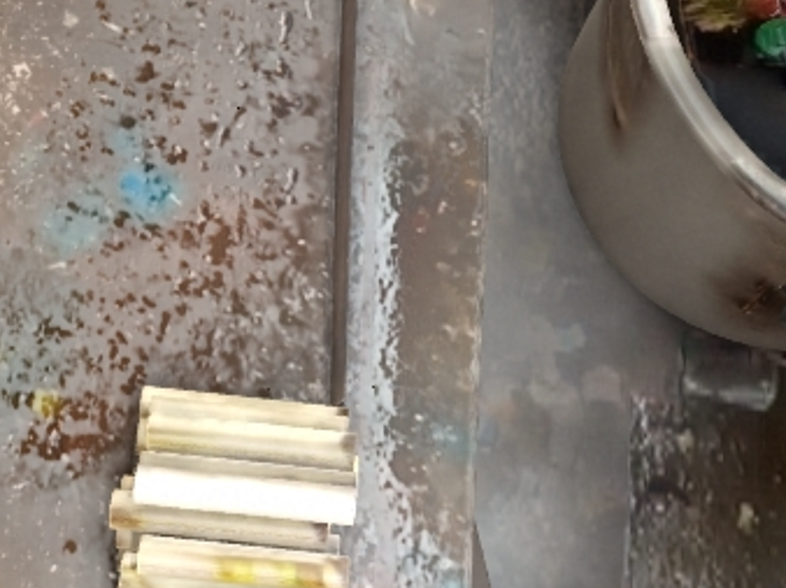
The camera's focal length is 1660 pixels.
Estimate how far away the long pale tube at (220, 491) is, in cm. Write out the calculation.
True size: about 12.6 cm
Edges: (134, 483), (355, 506)
Apparent size = sqrt((355 - 134)^2 + (506 - 483)^2) = 222 px
Depth = focal length * true size / apparent size = 1660 * 12.6 / 222 = 94.2 cm
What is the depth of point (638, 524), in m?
1.802
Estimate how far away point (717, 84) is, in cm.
148.1
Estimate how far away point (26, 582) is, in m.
1.010
